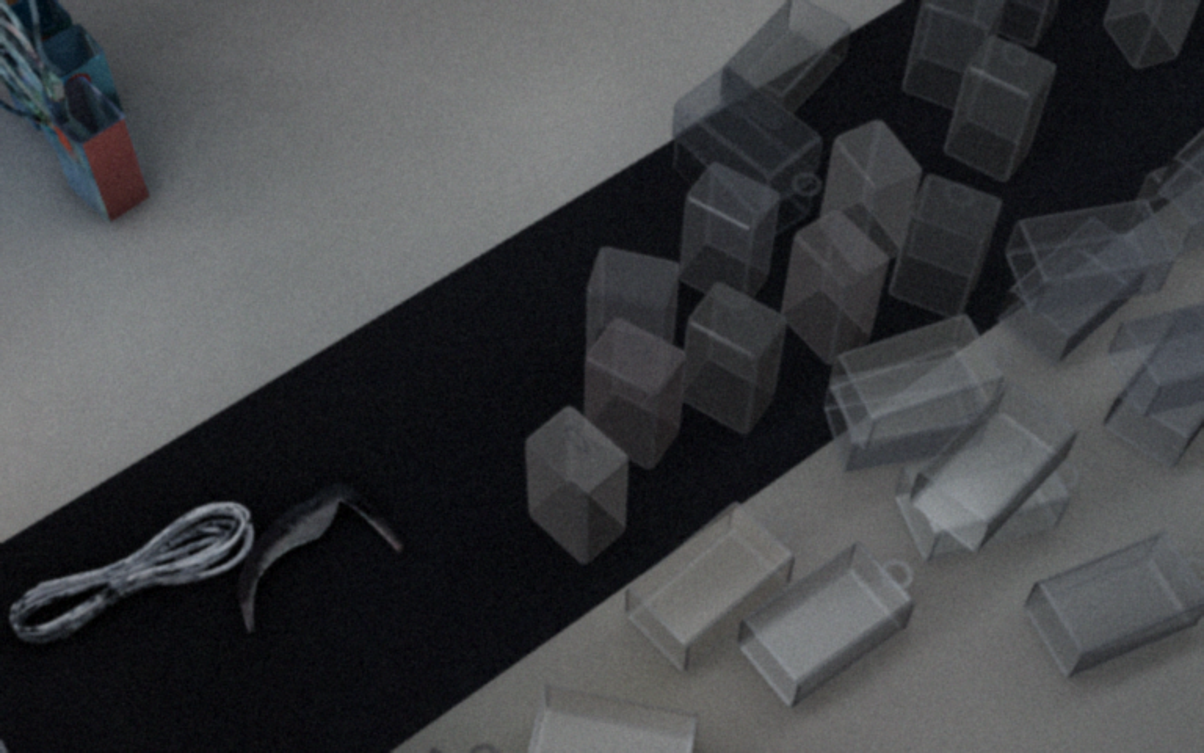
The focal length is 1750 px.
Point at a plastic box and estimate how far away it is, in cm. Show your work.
Location: (1131, 256)
Edges: (1088, 208), (1103, 301)
Size in the image = sqrt((1103 - 1088)^2 + (301 - 208)^2) = 94 px
Real size ≈ 4.9 cm
Depth = focal length * real size / size in the image = 1750 * 4.9 / 94 = 91.2 cm
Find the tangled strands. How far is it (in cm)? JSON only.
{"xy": [25, 91], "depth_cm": 92.2}
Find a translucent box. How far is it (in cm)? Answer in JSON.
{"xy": [825, 272], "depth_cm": 88.9}
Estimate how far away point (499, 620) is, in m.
0.857
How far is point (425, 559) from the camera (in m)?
0.875
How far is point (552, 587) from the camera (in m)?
0.867
